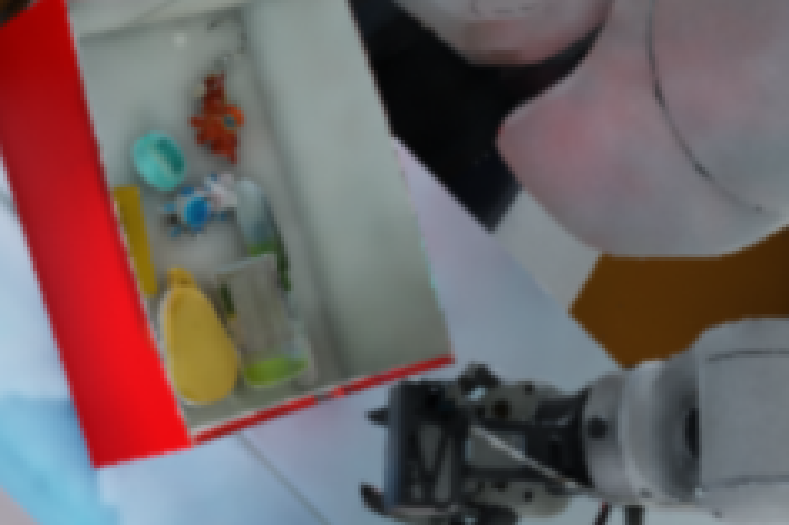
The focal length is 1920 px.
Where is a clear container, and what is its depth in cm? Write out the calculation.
Location: (265, 295)
Opposite edges: (240, 261), (272, 357)
Apparent span = √((272 − 240)² + (357 − 261)²) = 101 px
Real span ≈ 6.3 cm
Depth = focal length × real span ÷ apparent span = 1920 × 6.3 ÷ 101 = 119.8 cm
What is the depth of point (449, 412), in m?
0.989
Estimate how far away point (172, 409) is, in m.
1.076
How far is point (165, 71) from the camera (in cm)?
123.5
